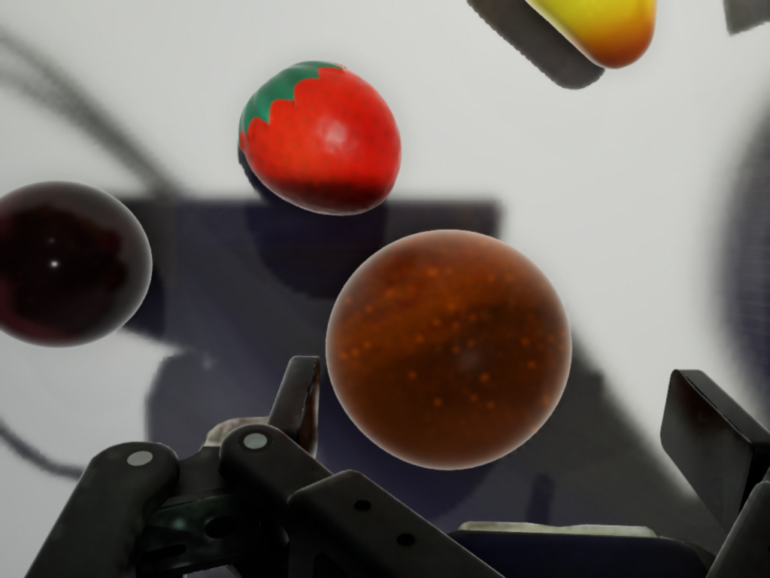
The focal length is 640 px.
<question>Sideways and up-down adjustment to point the claw at the small red fruit at pixel <325, 112>? Tell me briefly.</question>
<answer>The offset is 4.2 centimetres left and 6.7 centimetres up.</answer>
<question>hmm, the dark purple plum at pixel <58, 271>... left of my hand or right? Tell me briefly.</question>
<answer>Should be left.</answer>
<question>How far are the fingers' ends from the point at <256, 123>? Tell me briefly.</question>
<answer>Around 9.0 centimetres to the point at <256, 123>.</answer>
